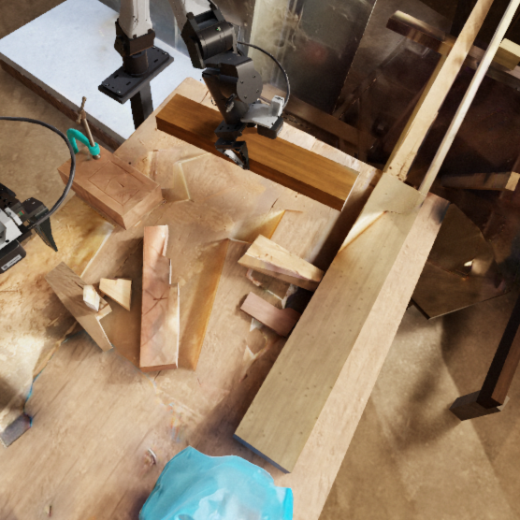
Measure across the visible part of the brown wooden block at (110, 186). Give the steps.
Physical span ≈ 12.0 cm
Endpoints: (95, 207), (128, 163)
Span in the image = √((128 - 95)² + (207 - 163)²) = 55 px
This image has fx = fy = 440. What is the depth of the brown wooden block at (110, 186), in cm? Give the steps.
Distance from the camera = focal length · physical span / span in the image = 440 · 12.0 / 55 = 96.0 cm
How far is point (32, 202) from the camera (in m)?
0.62
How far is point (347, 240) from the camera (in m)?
0.93
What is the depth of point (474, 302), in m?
1.71
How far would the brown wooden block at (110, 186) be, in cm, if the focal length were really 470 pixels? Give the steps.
Distance from the camera = focal length · physical span / span in the image = 470 · 12.0 / 55 = 102.5 cm
